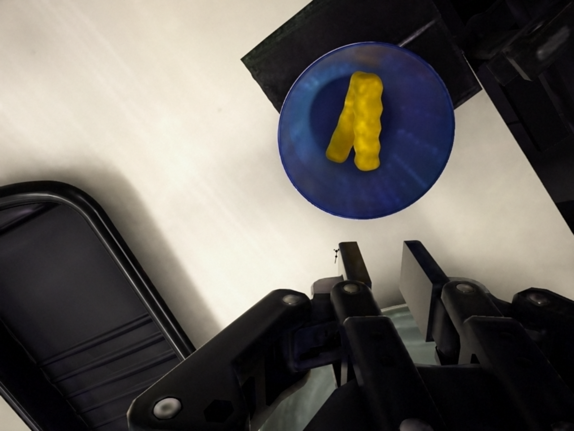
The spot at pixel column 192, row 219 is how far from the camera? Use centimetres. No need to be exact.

29 cm.

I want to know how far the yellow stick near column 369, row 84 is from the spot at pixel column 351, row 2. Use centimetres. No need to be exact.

7 cm.

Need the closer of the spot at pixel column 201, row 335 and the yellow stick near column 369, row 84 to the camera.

The yellow stick near column 369, row 84.

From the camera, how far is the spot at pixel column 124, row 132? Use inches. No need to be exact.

11 in.

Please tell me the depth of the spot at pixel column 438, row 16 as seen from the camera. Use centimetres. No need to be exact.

24 cm.

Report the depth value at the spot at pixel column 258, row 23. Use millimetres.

247 mm.

